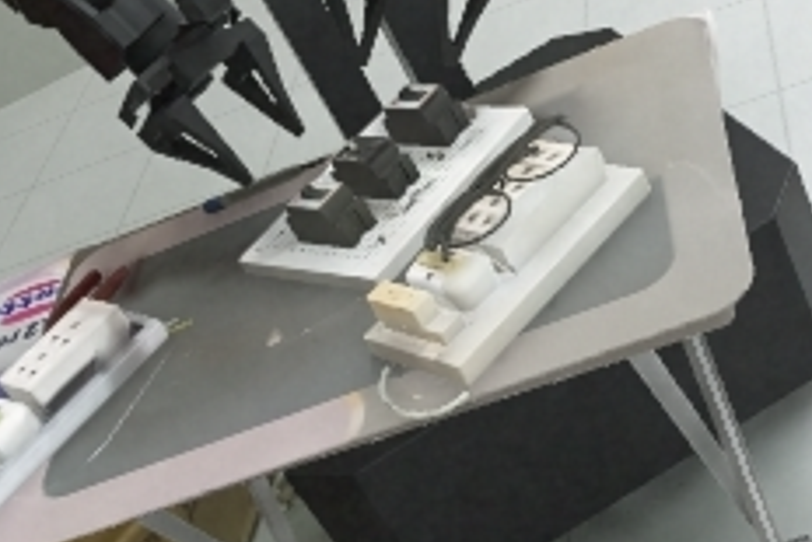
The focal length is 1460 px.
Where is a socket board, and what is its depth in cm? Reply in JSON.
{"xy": [558, 229], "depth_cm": 97.7}
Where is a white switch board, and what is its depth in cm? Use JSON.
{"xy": [96, 333], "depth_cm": 109.5}
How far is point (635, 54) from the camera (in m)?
1.154
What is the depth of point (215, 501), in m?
1.732
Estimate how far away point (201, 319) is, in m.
1.128
